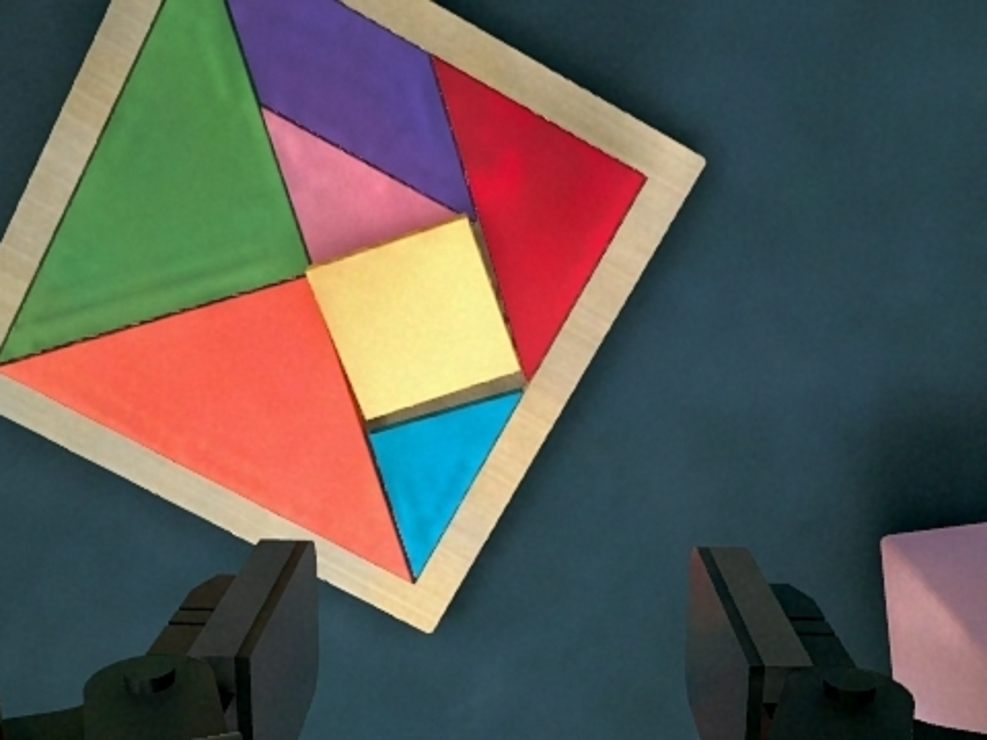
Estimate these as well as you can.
Q1. Where do I need to move, side to side and up and down, to be pointing at the surface at (x=465, y=97), in cm?
A1. Correction is 0.9 centimetres left and 6.8 centimetres up.

Q2. Lateral offset direction of the surface at (x=426, y=109) relative to the TCP: left or right?
A2. For the surface at (x=426, y=109), it's left.

Q3. Give the straight-line distance between the surface at (x=284, y=286) and the tool tip. Measure in cm.
A3. That's about 11.4 centimetres.

Q4. Quick check: fingertips to the surface at (x=465, y=97), along the approach axis, how far, in cm?
A4. Around 10.0 centimetres to go.

Q5. In the wrist camera image, does the gripper need to move up or down to point straight at the surface at (x=426, y=109)?
A5. Go up to aim at the surface at (x=426, y=109).

